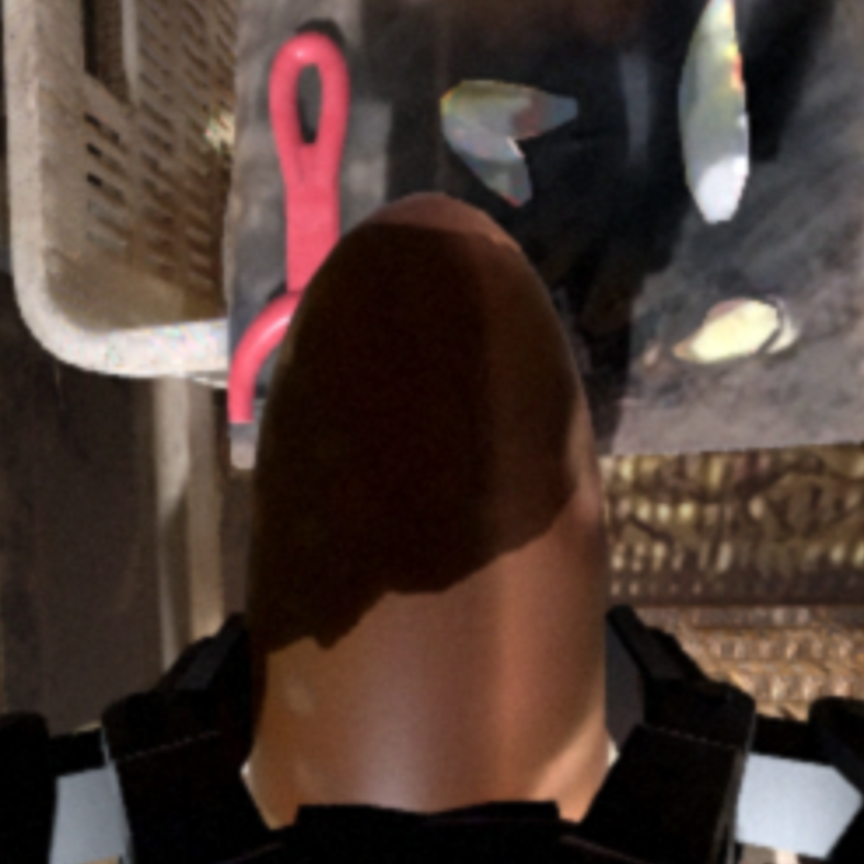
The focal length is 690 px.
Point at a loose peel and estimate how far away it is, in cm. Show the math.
Position in the image: (704, 68)
Edges: (703, 13), (722, 220)
Size in the image = sqrt((722 - 703)^2 + (220 - 13)^2) = 208 px
True size: about 6.5 cm
Depth = focal length * true size / size in the image = 690 * 6.5 / 208 = 21.6 cm
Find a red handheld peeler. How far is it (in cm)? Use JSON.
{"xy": [309, 47], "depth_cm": 24.2}
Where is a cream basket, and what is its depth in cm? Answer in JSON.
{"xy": [96, 292], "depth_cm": 31.9}
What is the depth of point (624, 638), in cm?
12.7
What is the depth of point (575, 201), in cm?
23.4
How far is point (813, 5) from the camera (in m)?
0.22
